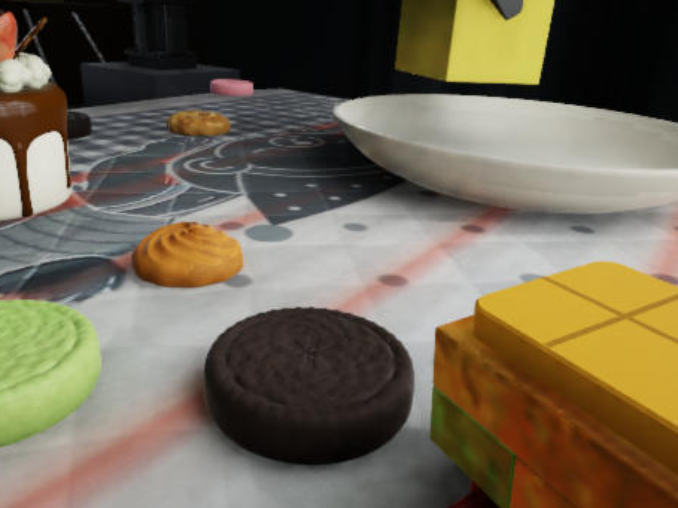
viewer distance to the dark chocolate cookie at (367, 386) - 11 centimetres.
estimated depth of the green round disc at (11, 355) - 11 centimetres.
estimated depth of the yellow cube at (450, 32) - 29 centimetres.
